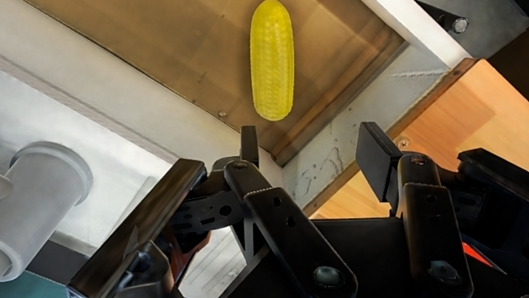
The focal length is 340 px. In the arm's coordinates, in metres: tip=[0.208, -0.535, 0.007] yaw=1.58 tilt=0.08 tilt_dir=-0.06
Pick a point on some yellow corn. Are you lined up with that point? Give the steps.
Yellow corn: at (275, 46)
Where the gripper would land: (285, 70)
Gap right in the image ≈ -0.008 m
Gap up in the image ≈ 0.018 m
Image right, in the arm's axes = (cos(yaw), sin(yaw)) = (cos(1.58), sin(1.58)) = (-0.009, 1.000)
Image up, in the arm's axes = (-sin(yaw), cos(yaw)) = (-1.000, -0.009)
Move = gap right × image right + gap up × image up = -0.008 × (-0.009, 1.000) + 0.018 × (-1.000, -0.009) = (-0.018, -0.008) m
Goal = tip + move = (0.208, -0.535) + (-0.018, -0.008) = (0.190, -0.543) m
Length of the move = √((-0.018)² + (-0.008)²) = 0.01970 m
Lined up (within 0.02 m)? 0.01970 < 0.02, so yes
